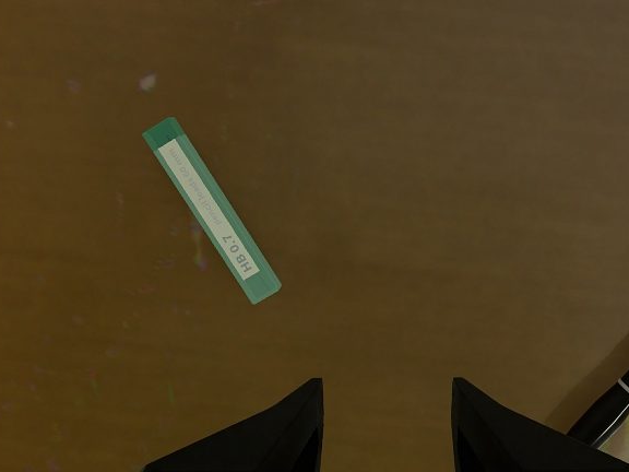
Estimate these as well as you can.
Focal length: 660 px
> Compute the real length of the clear green lead case.
6.5 cm.
> What's the minimum gripper opening that fits around the clear green lead case?
1.2 cm.
> For this image, determine the depth of the clear green lead case.
21.7 cm.
